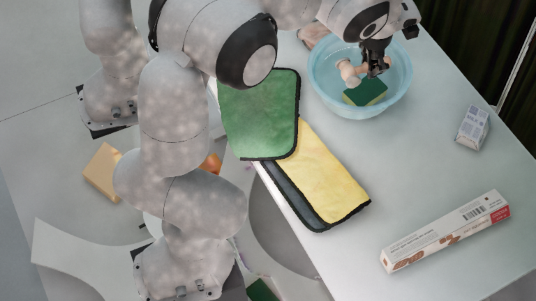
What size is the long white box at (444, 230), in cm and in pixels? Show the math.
Real span ~ 31.4 cm
Opposite edges: (381, 262), (505, 200)
Span in the image = sqrt((505 - 381)**2 + (262 - 200)**2) = 139 px
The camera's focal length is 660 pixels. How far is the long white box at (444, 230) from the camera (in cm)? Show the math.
Depth = focal length * real span / span in the image = 660 * 31.4 / 139 = 149.1 cm
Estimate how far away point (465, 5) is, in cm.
204.5
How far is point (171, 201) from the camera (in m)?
1.133
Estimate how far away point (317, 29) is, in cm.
178.2
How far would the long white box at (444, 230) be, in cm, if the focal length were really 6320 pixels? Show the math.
Depth = focal length * real span / span in the image = 6320 * 31.4 / 139 = 1427.7 cm
